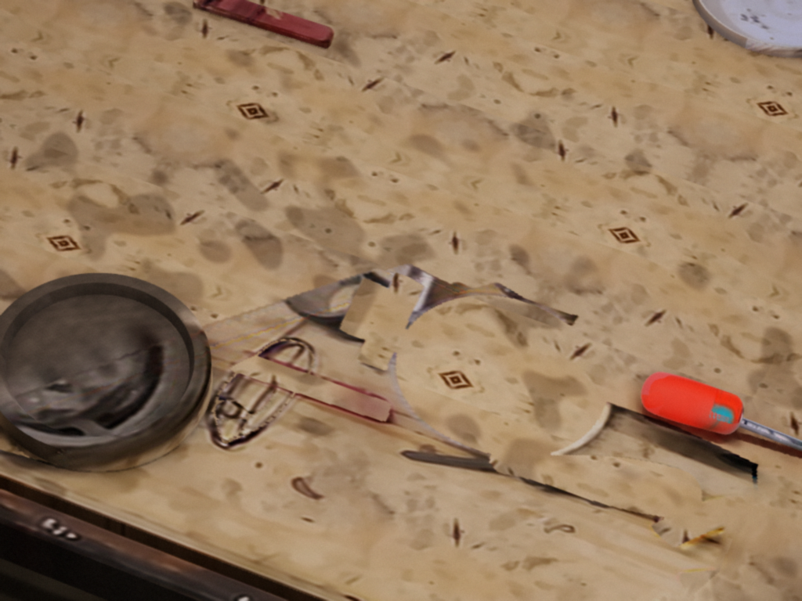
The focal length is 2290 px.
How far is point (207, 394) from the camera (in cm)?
118.7
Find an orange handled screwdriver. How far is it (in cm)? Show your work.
Pixel: (685, 400)
Endpoints: (717, 432), (730, 392)
Apparent span = sqrt((730 - 717)**2 + (432 - 392)**2) = 42 px
Actual span ~ 2.2 cm
Depth = focal length * actual span / apparent span = 2290 * 2.2 / 42 = 120.0 cm
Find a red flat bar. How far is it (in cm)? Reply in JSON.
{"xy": [271, 23], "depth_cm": 138.9}
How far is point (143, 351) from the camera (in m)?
1.198
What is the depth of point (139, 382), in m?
1.184
